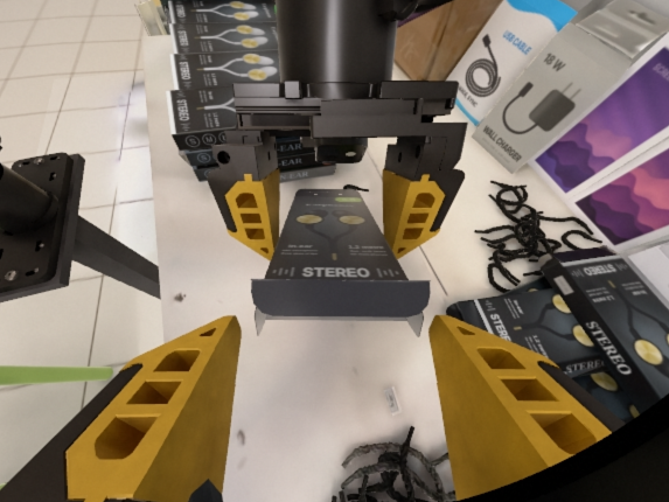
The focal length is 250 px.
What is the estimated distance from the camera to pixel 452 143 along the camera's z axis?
0.12 m

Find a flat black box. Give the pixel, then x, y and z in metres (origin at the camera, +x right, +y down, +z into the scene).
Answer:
(593, 292), at (0.268, 0.044, 0.271)

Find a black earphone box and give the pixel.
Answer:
(340,239)

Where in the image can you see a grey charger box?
(558, 69)

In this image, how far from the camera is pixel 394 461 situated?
210 mm

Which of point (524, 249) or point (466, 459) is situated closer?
point (466, 459)

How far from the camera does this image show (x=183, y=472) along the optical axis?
0.06 m

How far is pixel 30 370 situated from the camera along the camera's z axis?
0.48 metres

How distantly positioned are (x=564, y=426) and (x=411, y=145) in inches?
4.67

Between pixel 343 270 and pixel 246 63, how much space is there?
0.32m

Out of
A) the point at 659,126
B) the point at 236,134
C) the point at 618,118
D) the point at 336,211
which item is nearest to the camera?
the point at 236,134

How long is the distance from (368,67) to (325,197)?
6.01 inches

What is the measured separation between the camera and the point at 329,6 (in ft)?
0.32

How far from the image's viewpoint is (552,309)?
276 millimetres

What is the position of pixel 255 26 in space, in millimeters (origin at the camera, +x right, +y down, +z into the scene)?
(-114, -317, 350)

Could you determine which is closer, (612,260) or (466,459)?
(466,459)

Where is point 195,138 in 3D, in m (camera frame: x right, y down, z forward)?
(-0.141, -0.113, 0.245)

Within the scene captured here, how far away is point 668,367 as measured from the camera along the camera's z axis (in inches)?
9.23

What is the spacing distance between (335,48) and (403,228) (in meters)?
0.09

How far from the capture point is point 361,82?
10.9 centimetres
